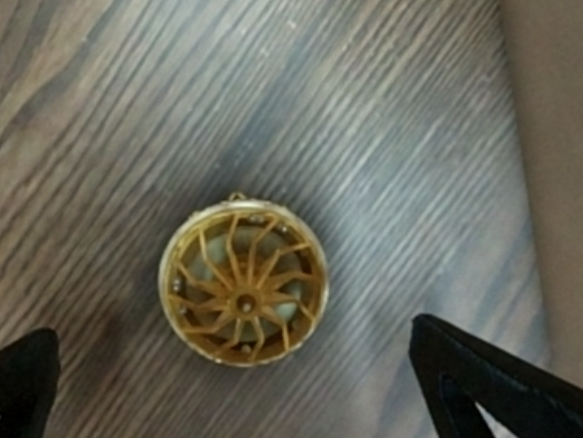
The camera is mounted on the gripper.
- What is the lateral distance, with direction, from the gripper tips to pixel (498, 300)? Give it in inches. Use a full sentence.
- The left/right displacement of pixel (498, 300) relative to the tool tip is 4 inches to the right.
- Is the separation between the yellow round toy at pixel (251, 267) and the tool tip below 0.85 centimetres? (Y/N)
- N
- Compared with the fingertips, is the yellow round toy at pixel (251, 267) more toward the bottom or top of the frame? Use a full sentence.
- The yellow round toy at pixel (251, 267) is closer to the top edge than the fingertips.
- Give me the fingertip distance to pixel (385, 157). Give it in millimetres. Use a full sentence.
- Pixel (385, 157) sits 80 millimetres from the gripper's fingertips.
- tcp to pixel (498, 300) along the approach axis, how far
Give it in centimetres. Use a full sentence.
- Measured along the approach axis, the fingertips are short of pixel (498, 300) by 3 centimetres.
